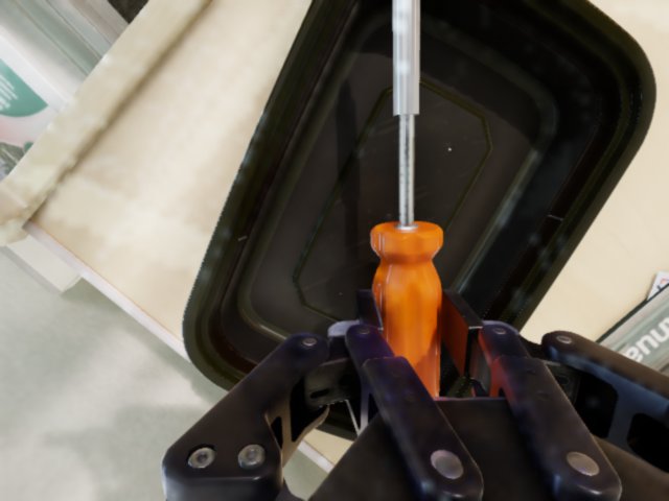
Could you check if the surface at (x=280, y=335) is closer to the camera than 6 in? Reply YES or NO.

NO

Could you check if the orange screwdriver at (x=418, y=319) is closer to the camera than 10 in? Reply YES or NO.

YES

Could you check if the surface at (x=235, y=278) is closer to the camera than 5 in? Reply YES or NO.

NO

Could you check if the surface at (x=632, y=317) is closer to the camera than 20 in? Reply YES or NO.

YES

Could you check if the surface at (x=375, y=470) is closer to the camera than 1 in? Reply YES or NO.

NO

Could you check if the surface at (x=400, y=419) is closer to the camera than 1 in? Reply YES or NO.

NO

